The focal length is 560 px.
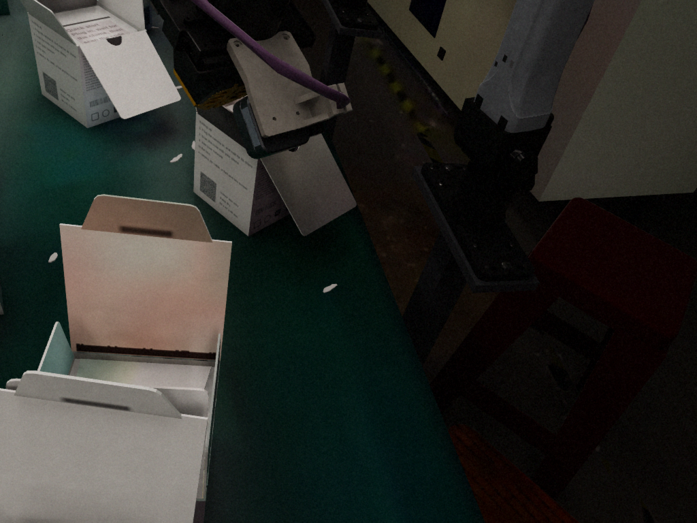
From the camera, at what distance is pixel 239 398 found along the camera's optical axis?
1.459 ft

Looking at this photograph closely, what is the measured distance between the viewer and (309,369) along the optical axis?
47.8cm

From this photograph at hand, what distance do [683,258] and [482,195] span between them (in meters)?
0.730

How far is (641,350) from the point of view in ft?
3.237

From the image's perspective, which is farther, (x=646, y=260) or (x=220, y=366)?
(x=646, y=260)

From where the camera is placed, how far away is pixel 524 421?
3.934 ft

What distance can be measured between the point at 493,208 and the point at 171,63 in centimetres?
49.3

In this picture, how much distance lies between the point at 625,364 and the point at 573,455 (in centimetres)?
26.5

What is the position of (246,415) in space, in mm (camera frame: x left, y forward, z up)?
(79, 436, -119)

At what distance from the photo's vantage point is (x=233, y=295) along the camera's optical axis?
1.696ft

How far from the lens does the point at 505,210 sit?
640mm

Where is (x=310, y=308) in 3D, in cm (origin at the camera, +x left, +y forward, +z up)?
(3.6, 52.6, -4.4)

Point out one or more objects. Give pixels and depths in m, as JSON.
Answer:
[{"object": "open white box", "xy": [94, 63], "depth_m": 0.589}]

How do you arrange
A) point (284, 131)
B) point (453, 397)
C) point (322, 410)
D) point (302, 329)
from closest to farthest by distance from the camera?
point (284, 131) → point (322, 410) → point (302, 329) → point (453, 397)

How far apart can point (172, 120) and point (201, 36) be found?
34.1cm

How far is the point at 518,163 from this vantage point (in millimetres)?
553

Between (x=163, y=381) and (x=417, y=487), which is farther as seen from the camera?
(x=417, y=487)

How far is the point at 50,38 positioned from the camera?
1.982ft
